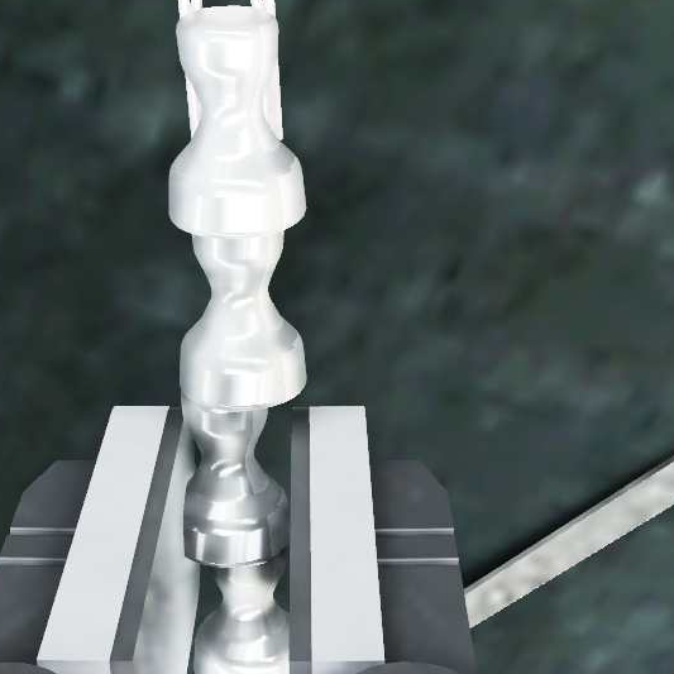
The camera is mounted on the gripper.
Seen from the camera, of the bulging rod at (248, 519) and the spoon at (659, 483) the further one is the spoon.
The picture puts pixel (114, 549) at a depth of ten centimetres.
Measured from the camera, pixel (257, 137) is ten centimetres away.
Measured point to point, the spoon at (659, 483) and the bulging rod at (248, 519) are eight centimetres apart.
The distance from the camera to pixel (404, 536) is eleven centimetres.
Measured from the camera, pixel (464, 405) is eighteen centimetres away.
